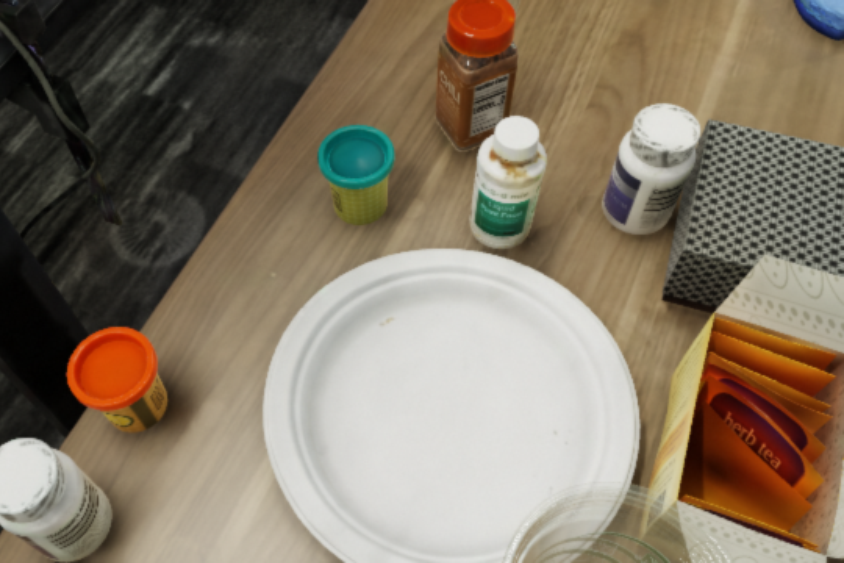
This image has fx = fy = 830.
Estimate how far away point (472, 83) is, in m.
0.555
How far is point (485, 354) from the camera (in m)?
0.525
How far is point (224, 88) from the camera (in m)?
2.165
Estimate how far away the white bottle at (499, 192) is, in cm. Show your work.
True span ≈ 4.1 cm
Endpoints: (473, 188), (537, 198)
Span in pixels = √((537 - 473)² + (198 - 188)²) = 65 px
Distance = focal length × true span / span in pixels = 830 × 4.1 / 65 = 52.4 cm
